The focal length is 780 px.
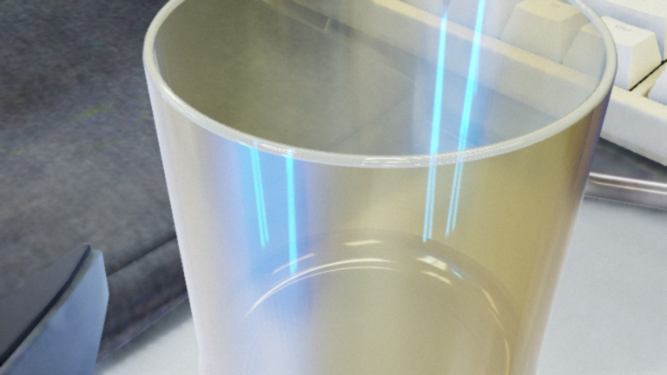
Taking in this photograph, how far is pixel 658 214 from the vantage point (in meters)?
0.23

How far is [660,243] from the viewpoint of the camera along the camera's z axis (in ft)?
0.72

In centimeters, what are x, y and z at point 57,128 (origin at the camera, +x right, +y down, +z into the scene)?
(-8.0, -1.7, 22.5)

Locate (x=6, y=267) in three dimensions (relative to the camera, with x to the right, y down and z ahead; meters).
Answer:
(-0.076, 0.019, 0.180)

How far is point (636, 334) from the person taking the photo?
0.19 metres

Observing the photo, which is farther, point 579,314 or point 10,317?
point 579,314

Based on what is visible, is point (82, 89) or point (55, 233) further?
point (82, 89)

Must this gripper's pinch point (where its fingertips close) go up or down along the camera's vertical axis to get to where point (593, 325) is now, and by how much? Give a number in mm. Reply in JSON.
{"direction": "down", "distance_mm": 20}

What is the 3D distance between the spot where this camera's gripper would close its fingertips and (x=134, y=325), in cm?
9.4

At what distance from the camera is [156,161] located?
21.0cm

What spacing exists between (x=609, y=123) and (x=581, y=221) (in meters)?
0.03

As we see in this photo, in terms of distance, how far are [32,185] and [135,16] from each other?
0.10 m

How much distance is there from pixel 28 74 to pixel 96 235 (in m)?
0.09

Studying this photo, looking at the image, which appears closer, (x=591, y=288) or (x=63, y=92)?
(x=591, y=288)

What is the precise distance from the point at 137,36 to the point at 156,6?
24 millimetres

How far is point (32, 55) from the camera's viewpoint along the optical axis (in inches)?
10.25

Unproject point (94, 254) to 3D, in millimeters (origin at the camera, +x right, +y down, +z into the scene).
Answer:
(-34, 9, 110)

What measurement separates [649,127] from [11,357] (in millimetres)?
185

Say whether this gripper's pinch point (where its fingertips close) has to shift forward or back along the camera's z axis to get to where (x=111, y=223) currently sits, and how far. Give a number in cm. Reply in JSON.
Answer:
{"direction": "forward", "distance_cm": 7.7}

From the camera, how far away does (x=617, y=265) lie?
8.43 inches

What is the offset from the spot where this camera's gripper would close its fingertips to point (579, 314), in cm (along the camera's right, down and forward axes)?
(5.3, 1.8, 8.5)

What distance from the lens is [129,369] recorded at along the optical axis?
186 mm

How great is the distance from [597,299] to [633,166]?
52mm

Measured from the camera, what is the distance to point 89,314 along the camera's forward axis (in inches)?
4.19

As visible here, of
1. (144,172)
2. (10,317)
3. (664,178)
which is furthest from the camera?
(664,178)

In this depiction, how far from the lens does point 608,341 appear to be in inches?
7.58

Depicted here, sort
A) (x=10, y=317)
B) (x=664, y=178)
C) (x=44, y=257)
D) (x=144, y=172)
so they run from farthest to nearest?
(x=664, y=178) > (x=144, y=172) > (x=44, y=257) > (x=10, y=317)
